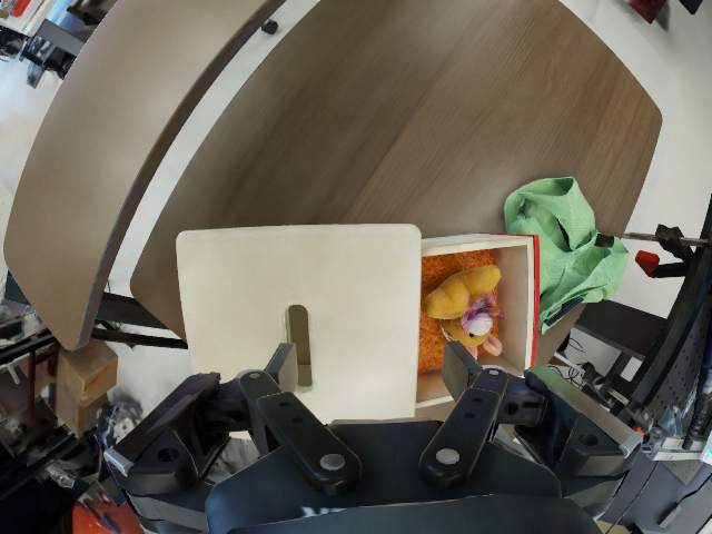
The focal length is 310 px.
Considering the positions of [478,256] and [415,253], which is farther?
[478,256]

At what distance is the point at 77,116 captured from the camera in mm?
145

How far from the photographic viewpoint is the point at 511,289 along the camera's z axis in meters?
0.226

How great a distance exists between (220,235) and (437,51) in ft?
0.907

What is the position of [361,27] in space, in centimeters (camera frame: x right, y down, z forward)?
(0.5, -24.9, 25.8)

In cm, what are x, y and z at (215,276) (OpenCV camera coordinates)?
(-8.5, 0.6, 17.5)

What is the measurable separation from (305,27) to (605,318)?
68.1 centimetres

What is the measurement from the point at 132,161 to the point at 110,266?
75 millimetres

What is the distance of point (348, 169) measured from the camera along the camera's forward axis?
0.278 meters

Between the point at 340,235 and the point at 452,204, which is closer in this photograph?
the point at 340,235

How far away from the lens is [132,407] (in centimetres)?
105.7

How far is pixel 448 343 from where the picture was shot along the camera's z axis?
14.5 centimetres

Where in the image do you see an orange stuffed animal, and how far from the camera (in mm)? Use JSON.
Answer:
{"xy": [472, 288], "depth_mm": 204}

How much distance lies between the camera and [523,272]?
0.207m

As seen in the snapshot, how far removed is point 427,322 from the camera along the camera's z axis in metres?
0.233

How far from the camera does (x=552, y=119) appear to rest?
27.0cm

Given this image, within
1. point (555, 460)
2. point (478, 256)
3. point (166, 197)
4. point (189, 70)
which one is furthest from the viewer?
point (166, 197)

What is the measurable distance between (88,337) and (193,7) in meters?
0.254
